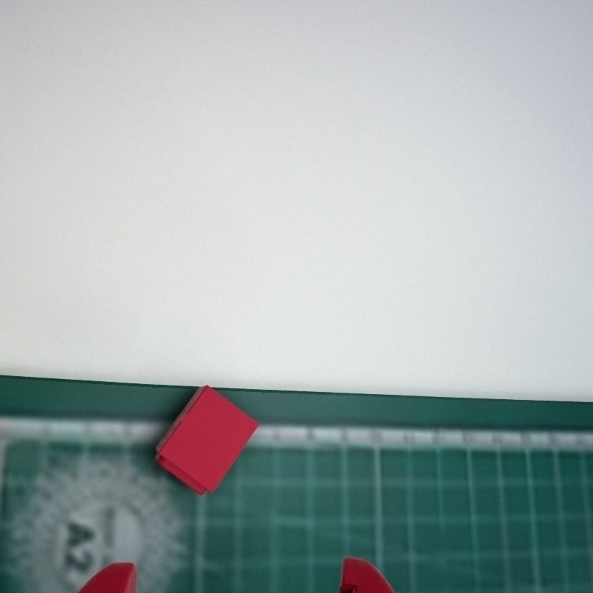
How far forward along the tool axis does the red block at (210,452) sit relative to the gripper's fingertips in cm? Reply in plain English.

Something like 3.1cm.

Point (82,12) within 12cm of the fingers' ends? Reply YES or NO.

NO

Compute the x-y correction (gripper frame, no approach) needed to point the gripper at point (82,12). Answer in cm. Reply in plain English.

Go 4.5cm left and 10.3cm up.

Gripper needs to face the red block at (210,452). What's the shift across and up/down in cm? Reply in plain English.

Roughly 0.4cm left and 0.1cm up.

